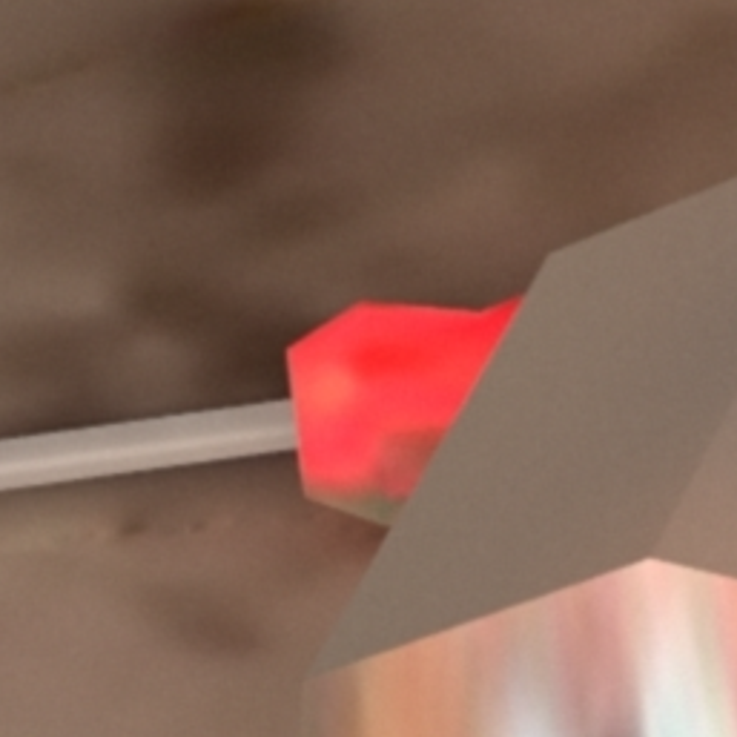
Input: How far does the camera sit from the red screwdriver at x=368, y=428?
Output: Approximately 0.483 meters.
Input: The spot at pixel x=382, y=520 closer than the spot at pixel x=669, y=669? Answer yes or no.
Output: No.
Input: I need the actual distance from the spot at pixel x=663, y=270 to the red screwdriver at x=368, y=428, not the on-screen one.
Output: Approximately 0.119 meters.
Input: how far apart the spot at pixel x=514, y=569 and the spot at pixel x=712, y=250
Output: Approximately 0.028 meters.
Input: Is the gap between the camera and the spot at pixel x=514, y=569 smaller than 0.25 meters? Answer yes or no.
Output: No.
